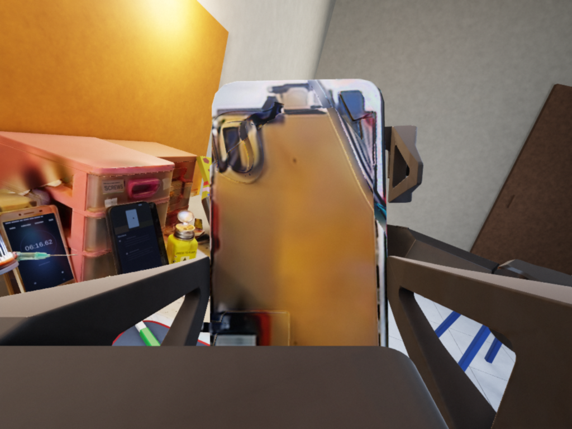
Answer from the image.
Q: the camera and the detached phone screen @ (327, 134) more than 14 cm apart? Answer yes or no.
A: no
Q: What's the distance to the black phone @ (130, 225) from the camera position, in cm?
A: About 43.9 cm.
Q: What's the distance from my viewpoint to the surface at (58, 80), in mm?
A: 493 mm or so.
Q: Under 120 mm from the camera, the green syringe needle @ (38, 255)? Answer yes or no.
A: no
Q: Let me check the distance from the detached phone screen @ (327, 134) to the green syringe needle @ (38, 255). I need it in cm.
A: That's roughly 22.1 cm.
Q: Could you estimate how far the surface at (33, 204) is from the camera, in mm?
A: 399 mm from the camera.
